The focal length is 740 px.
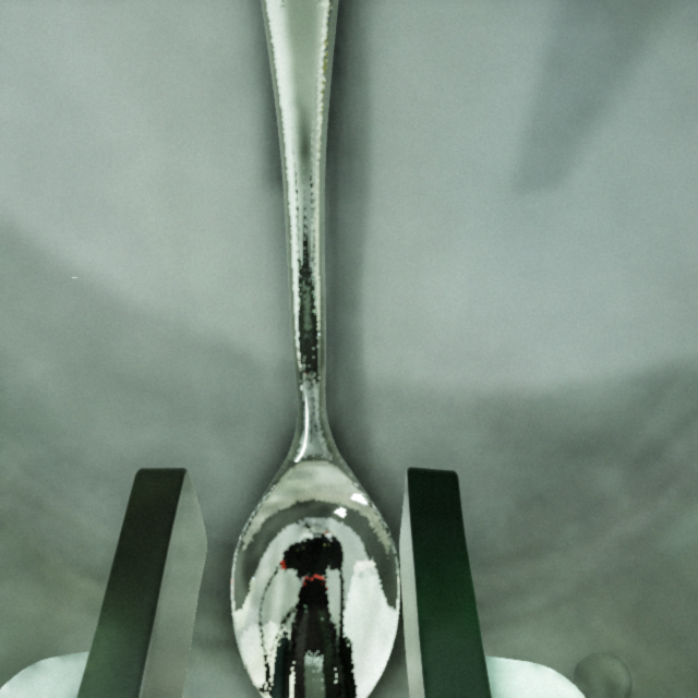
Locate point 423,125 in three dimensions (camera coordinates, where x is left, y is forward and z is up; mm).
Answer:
(-11, 106, 32)

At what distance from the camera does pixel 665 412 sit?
0.132 metres

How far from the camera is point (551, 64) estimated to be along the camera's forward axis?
102 mm

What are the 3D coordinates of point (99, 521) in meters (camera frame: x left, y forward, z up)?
(0.050, 0.147, -0.034)

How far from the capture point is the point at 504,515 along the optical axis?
146mm

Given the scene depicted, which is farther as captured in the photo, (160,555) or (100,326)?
(100,326)

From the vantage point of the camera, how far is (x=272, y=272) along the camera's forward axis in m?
0.119

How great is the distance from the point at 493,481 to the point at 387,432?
0.078ft

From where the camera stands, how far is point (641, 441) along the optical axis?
13.5 centimetres

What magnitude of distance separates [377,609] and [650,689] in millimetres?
52

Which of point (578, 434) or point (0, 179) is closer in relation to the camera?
point (0, 179)

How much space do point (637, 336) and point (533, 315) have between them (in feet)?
0.060

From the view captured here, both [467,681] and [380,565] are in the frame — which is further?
[380,565]

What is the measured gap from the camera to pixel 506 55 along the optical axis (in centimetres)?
10.1

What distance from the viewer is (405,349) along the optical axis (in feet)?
0.414

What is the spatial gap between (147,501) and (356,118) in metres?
0.060

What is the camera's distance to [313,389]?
116mm

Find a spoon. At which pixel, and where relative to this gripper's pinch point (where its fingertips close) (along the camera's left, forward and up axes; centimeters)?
[333,532], offset (-0.3, 3.7, -1.4)
